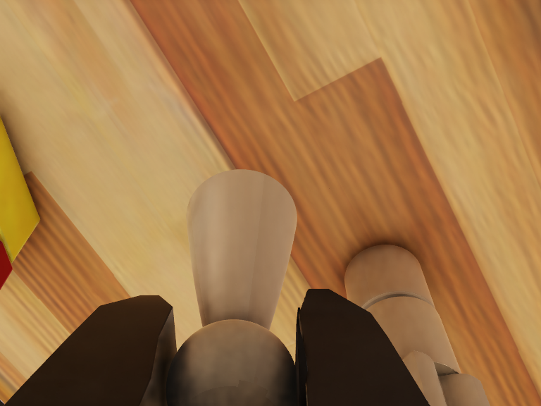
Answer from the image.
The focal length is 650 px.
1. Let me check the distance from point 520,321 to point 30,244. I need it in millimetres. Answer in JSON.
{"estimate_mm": 186}
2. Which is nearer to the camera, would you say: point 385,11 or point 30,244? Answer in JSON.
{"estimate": "point 385,11"}
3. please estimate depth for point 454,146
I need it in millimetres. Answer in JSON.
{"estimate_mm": 217}
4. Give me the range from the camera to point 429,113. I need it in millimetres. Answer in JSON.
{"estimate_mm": 211}
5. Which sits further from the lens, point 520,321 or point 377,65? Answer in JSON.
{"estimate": "point 520,321"}
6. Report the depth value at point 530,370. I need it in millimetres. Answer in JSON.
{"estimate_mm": 263}
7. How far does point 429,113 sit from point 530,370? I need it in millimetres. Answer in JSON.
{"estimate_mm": 121}
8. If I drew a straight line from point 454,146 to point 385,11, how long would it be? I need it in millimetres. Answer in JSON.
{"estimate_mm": 51}
